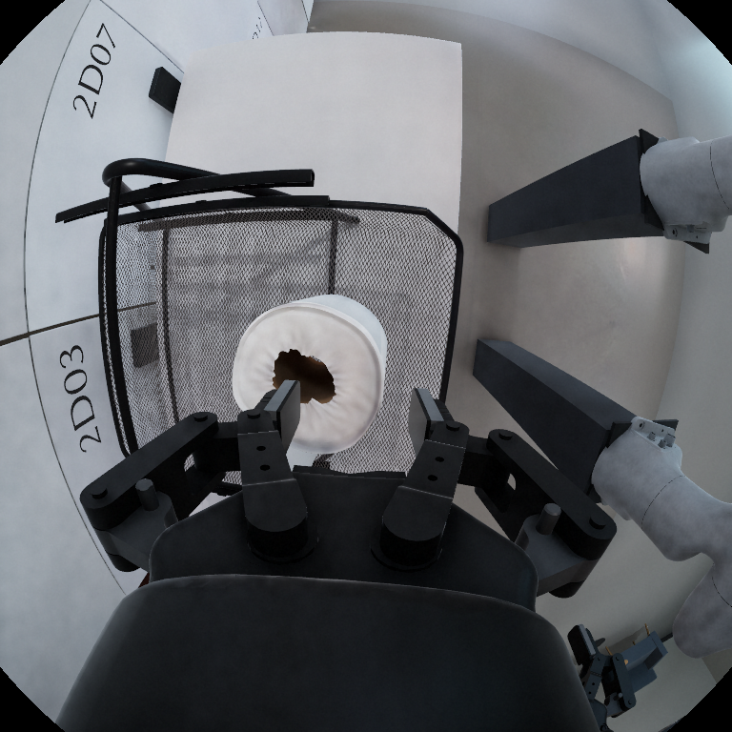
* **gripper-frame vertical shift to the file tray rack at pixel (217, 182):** 0.120m up.
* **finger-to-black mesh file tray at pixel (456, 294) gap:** 0.169m.
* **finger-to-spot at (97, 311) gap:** 0.341m.
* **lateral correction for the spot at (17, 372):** 0.308m left.
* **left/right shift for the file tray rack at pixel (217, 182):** 0.082m left.
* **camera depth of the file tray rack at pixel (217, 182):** 0.158m.
